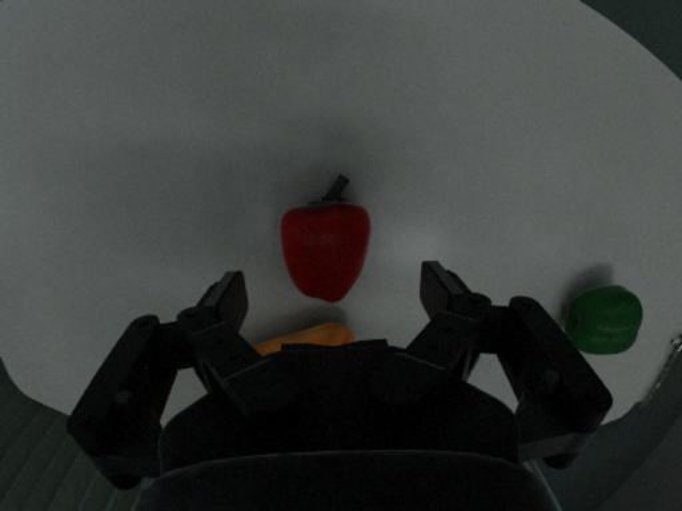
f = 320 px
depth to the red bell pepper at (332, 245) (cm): 19
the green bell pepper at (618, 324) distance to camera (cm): 22
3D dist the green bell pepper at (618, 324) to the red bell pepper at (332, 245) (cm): 29
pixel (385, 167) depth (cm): 23
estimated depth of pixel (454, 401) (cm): 6
